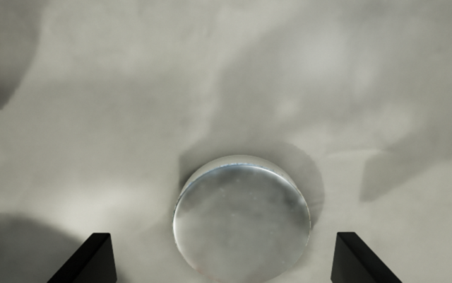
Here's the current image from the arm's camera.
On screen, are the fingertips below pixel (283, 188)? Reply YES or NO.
YES.

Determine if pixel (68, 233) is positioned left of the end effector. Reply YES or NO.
YES

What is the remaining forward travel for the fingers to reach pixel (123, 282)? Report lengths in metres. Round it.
Estimated 0.02 m.

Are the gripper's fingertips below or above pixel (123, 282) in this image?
In the image, the gripper's fingertips are above pixel (123, 282).

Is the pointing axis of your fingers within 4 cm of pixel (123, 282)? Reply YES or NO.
NO

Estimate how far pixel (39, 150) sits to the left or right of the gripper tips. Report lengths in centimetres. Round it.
Close to 9 cm to the left.

